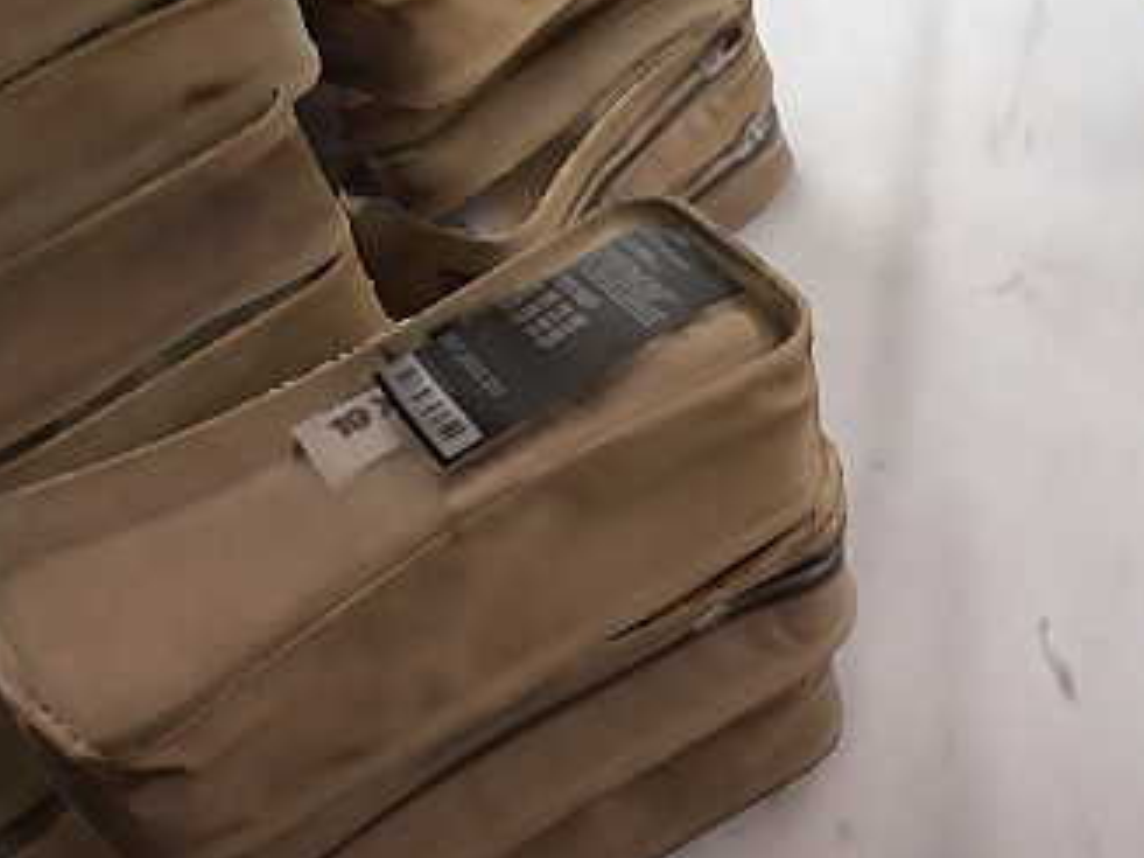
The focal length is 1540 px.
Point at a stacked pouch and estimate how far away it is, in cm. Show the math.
Position in the image: (446, 530)
Edges: (21, 728), (811, 348)
Size in the image = √((811 - 21)² + (728 - 348)²) = 877 px
True size ≈ 18.2 cm
Distance = focal length × true size / size in the image = 1540 × 18.2 / 877 = 32.0 cm
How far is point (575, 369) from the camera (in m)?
0.362
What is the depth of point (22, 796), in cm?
41.0
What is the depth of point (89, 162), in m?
0.355
